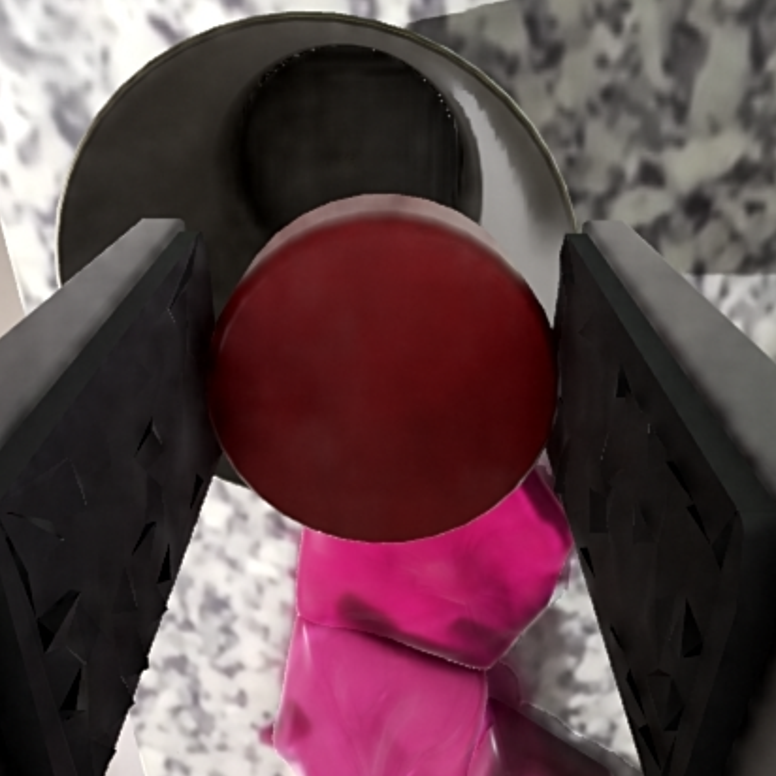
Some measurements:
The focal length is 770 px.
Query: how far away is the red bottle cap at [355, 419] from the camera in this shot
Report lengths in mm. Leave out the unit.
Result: 72
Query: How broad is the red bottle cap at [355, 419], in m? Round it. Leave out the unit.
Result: 0.03
